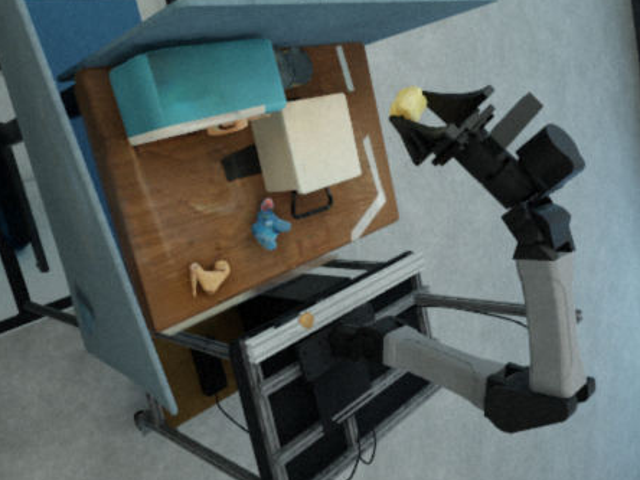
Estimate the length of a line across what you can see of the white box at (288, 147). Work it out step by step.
True size ~ 23.6 cm
Opposite edges: (220, 162), (352, 134)
Size in the image = sqrt((352 - 220)**2 + (162 - 134)**2) = 135 px
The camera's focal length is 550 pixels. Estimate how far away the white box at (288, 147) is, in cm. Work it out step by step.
Distance = focal length * true size / size in the image = 550 * 23.6 / 135 = 96.1 cm
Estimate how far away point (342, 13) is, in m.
0.789
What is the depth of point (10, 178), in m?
1.254
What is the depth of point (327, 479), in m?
1.026
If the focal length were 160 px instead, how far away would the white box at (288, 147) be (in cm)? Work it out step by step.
Distance = focal length * true size / size in the image = 160 * 23.6 / 135 = 28.0 cm
